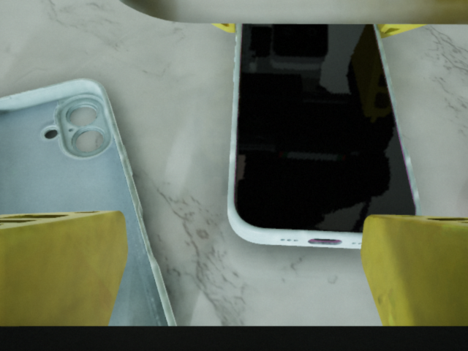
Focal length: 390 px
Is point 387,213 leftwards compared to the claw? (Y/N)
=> N.
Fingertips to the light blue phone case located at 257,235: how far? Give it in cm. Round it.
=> Looks like 4 cm.
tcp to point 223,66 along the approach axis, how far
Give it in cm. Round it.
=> Looks like 14 cm.
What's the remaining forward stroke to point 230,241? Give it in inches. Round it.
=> Looks like 2 in.
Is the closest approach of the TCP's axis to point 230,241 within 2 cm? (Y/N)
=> N.
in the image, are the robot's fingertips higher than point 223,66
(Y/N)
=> N.
